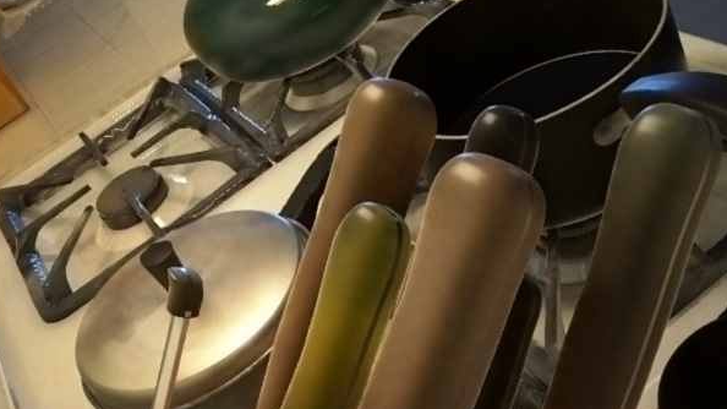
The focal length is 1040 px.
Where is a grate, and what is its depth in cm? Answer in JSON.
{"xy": [43, 285], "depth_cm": 84.7}
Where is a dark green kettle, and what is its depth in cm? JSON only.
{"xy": [274, 23], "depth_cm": 89.9}
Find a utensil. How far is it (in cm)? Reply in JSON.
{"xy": [184, 281], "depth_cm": 29.2}
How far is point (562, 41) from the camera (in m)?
0.738
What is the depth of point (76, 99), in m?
1.181
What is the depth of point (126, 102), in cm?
113.1
